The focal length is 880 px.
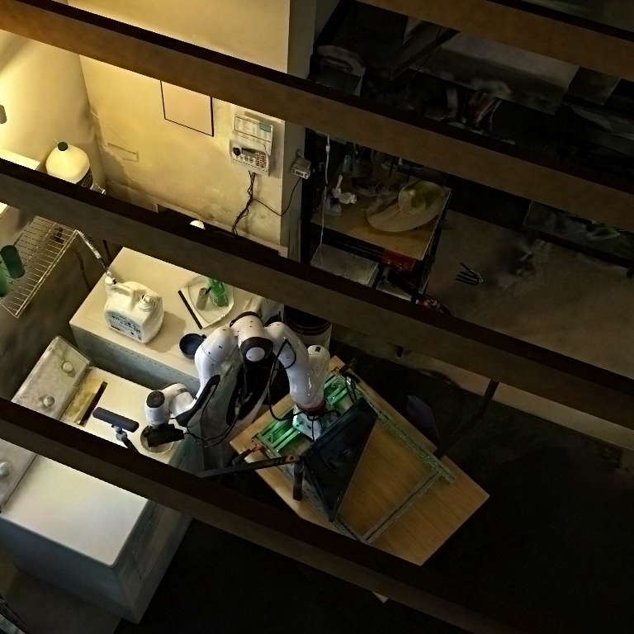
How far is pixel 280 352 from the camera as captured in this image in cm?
318.1

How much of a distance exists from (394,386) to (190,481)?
121.14 inches

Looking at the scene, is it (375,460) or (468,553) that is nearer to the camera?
(375,460)

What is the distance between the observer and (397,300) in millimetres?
2123

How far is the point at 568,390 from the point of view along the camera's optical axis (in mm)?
2089

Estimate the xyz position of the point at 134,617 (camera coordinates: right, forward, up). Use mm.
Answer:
(-831, 4026, -1374)

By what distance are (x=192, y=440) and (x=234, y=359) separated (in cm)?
38.9

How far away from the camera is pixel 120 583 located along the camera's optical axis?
3534 mm

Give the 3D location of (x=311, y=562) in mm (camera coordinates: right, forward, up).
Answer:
(-11, 1888, -526)

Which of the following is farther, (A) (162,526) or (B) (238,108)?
(A) (162,526)

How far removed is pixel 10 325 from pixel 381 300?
2.303m

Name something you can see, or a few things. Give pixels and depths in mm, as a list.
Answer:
- large white detergent jug (145,305): 3592 mm
- black angular panel (328,489): 3433 mm

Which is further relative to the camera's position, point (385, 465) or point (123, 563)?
point (385, 465)

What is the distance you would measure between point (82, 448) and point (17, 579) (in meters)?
2.694

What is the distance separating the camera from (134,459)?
73.93 inches

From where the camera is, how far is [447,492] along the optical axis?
3.623 m

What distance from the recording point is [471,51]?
3.507m

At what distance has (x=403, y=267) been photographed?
423.9 cm
